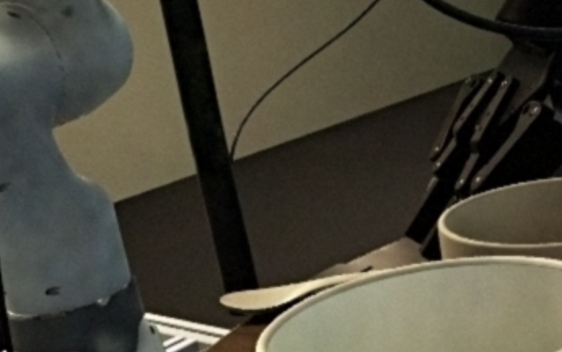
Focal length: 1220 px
Measured from the camera, the closer of pixel (83, 245) and pixel (460, 286) is pixel (460, 286).
From the viewpoint of this photo, pixel (473, 105) is 69 centimeters away.
The range from the camera to pixel (302, 303) is 32 centimeters.
Straight-line distance, pixel (95, 10) to pixel (302, 303): 71 centimeters.
Pixel (61, 10) lies at roughly 98 centimeters from the camera.
From the lens, pixel (95, 10) is about 100 centimeters away.
